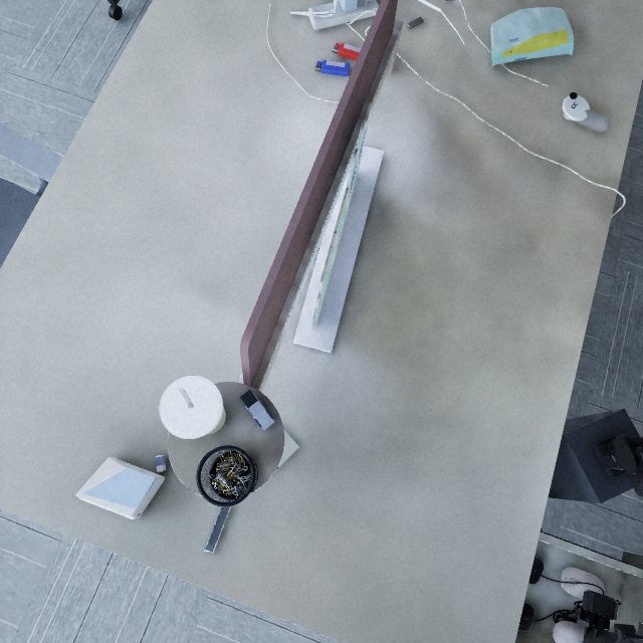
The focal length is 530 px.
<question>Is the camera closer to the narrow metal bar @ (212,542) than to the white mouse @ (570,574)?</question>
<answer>Yes</answer>
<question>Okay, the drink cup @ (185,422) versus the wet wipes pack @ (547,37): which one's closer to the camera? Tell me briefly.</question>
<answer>Looks like the drink cup.</answer>
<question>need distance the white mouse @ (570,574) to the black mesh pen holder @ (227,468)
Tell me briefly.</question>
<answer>That's roughly 0.843 m.</answer>
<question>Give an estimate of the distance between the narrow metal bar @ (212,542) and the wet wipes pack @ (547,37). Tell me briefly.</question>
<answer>~1.321 m</answer>
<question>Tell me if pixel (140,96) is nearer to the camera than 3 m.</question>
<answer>Yes</answer>
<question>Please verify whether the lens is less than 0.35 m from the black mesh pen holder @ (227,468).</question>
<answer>No</answer>
